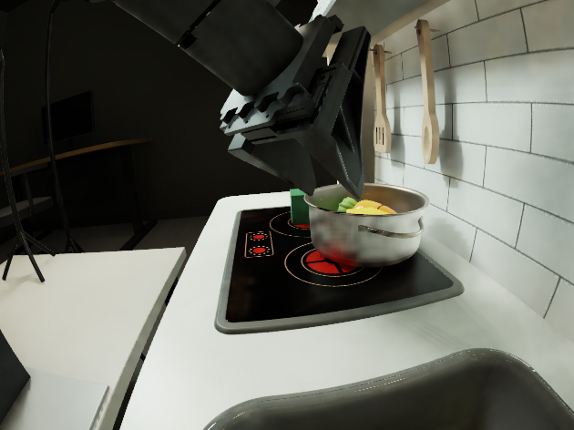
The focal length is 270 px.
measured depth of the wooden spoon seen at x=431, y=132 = 226 millimeters.
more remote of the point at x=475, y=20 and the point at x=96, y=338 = The point at x=96, y=338.
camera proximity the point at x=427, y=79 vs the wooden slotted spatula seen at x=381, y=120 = The point at x=427, y=79.
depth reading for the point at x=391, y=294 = 187 millimeters.
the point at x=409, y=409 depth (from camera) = 112 millimeters.
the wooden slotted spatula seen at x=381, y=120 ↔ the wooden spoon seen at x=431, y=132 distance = 124 millimeters.
